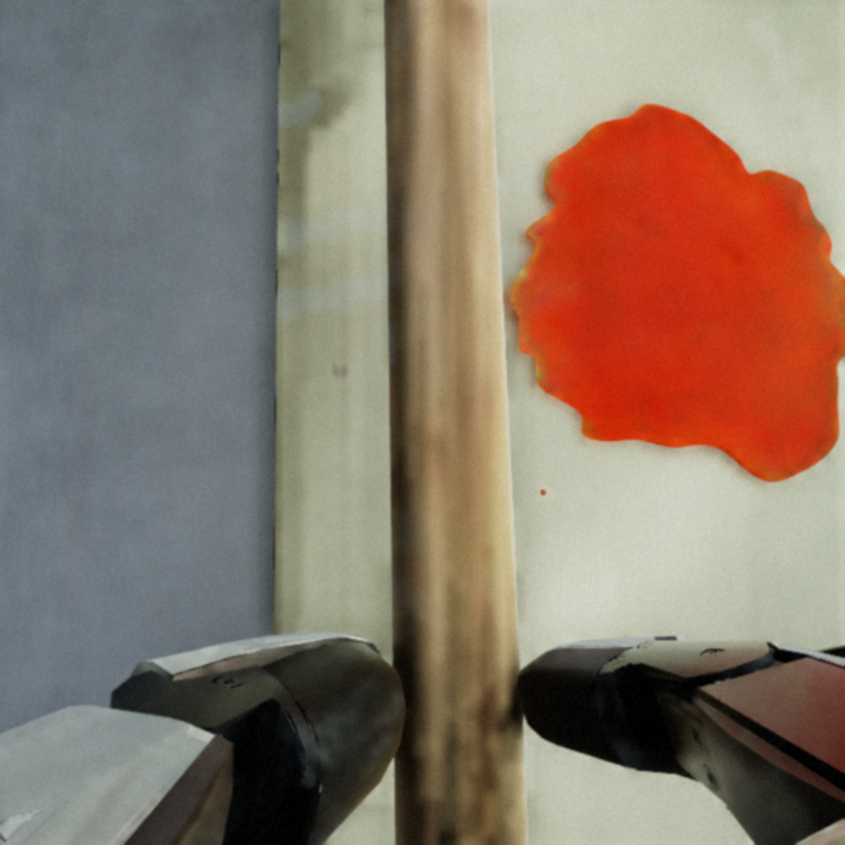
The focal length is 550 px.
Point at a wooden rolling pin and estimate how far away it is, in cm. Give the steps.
Pixel: (442, 197)
Edge pixels: (389, 423), (508, 421)
Apparent size = sqrt((508 - 389)^2 + (423 - 421)^2) = 119 px
True size: about 2.5 cm
Depth = focal length * true size / apparent size = 550 * 2.5 / 119 = 11.6 cm
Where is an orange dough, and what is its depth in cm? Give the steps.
Pixel: (720, 281)
Edge pixels: (655, 443), (727, 143)
Apparent size = sqrt((727 - 655)^2 + (443 - 143)^2) = 309 px
True size: about 9.5 cm
Depth = focal length * true size / apparent size = 550 * 9.5 / 309 = 16.9 cm
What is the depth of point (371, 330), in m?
0.163
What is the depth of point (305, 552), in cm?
15.3
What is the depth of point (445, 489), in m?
0.107
